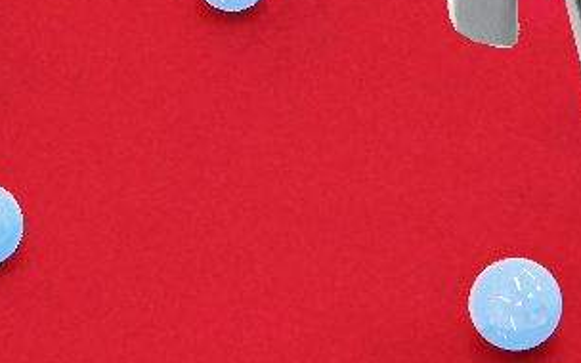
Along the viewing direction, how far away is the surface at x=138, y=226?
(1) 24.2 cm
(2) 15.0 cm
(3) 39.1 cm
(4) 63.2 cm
3
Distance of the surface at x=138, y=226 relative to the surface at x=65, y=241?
1.2 cm
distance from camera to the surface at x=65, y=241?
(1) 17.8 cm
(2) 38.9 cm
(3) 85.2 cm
2
